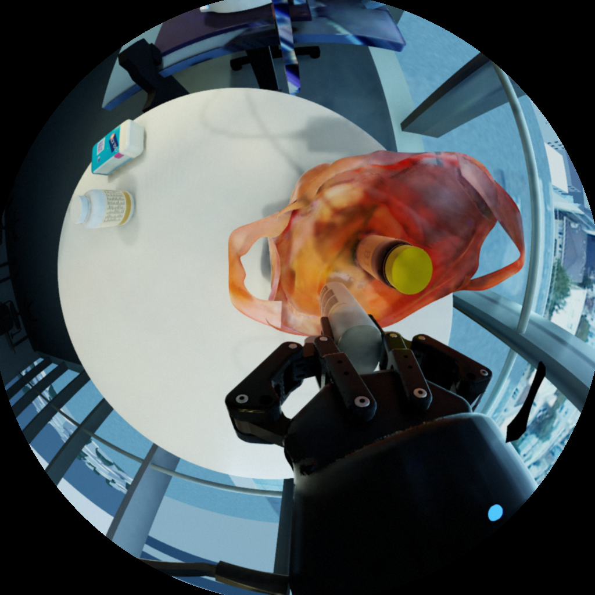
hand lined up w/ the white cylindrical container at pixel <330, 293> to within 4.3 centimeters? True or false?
True.

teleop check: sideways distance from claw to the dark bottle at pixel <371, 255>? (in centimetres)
It comes to 3.0 centimeters to the right.

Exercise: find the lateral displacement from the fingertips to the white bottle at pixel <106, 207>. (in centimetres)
29.3 centimeters to the left or so.

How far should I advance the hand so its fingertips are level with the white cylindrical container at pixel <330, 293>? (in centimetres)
About 2.4 centimeters along the axis.

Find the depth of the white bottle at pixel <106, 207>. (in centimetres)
About 17.8 centimeters from the camera.

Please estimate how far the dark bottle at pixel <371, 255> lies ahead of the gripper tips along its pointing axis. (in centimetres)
4.3 centimeters from the fingertips.

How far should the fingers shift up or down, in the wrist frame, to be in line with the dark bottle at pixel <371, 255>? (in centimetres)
Should be 5.4 centimeters up.

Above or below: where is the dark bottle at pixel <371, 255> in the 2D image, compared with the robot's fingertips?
In the 2D image, the dark bottle at pixel <371, 255> is above the robot's fingertips.

